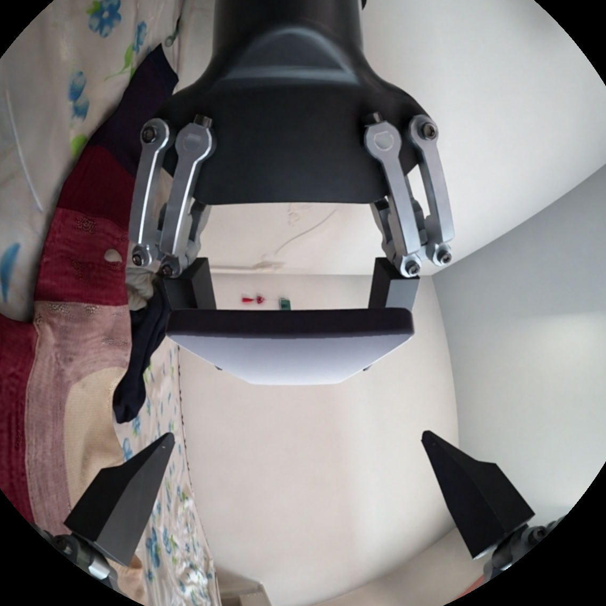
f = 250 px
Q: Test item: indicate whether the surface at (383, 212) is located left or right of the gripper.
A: Right.
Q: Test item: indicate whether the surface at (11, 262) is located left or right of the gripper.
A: Left.
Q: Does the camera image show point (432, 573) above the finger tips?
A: No.
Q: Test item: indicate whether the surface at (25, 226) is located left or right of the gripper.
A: Left.
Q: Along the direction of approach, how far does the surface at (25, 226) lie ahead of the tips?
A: 1.8 inches.
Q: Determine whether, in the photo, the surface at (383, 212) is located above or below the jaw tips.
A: Above.
